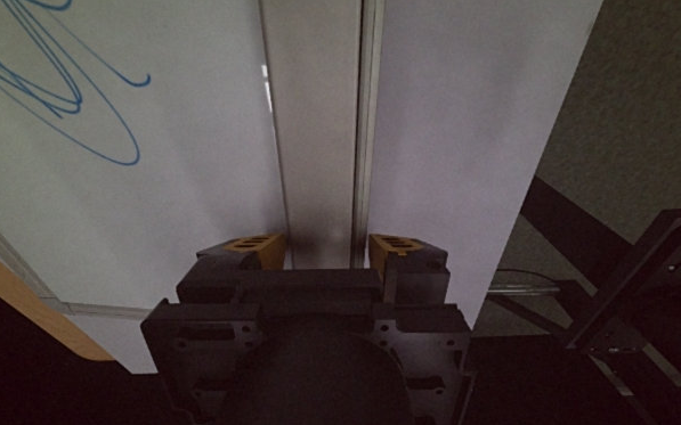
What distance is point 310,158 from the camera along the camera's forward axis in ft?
0.433

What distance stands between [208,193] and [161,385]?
1.269 m

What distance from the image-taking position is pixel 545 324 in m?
1.043

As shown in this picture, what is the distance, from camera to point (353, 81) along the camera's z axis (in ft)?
0.364

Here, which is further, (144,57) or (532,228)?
(532,228)

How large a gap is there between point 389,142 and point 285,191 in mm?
83

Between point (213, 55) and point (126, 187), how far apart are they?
0.107 metres

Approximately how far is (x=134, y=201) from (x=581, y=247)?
0.470 metres

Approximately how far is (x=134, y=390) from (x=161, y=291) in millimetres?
1243

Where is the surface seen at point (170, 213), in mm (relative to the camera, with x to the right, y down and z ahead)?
(-116, 1, 168)

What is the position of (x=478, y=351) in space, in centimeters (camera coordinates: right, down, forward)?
(61.0, 61.7, 115.1)

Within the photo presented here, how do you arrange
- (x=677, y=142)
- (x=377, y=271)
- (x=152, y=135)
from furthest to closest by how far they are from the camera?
(x=677, y=142) → (x=152, y=135) → (x=377, y=271)

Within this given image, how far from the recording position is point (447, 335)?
0.075 metres

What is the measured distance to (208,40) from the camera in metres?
0.112

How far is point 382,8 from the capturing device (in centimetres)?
9.8

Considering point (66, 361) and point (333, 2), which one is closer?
point (333, 2)

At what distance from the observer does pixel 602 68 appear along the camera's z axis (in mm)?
678

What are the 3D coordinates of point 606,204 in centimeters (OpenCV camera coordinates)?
(94.7, -2.9, 93.0)

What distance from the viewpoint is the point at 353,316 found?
0.080m

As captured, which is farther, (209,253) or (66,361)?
(66,361)

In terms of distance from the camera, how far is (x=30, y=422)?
0.803 metres

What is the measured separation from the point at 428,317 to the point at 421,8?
154 mm

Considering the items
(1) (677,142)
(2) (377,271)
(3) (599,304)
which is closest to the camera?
(2) (377,271)
